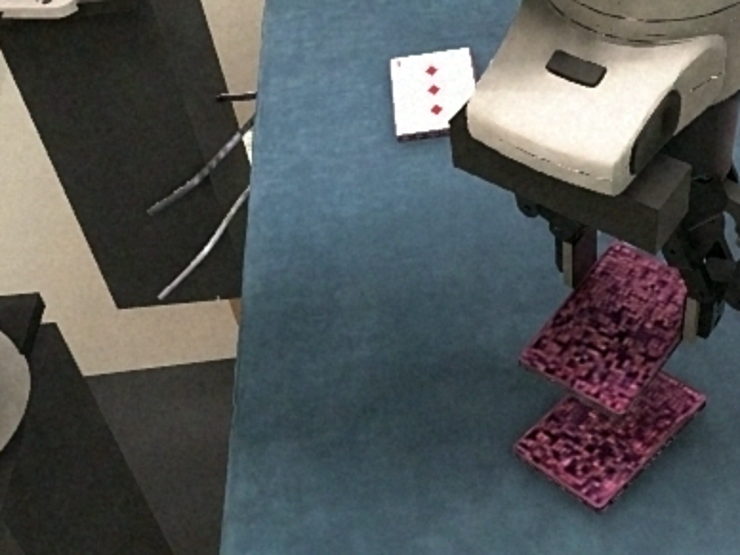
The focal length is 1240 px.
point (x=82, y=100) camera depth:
1.1 m.
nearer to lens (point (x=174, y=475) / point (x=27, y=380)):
Point (x=27, y=380).
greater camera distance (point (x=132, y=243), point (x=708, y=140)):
Point (x=132, y=243).
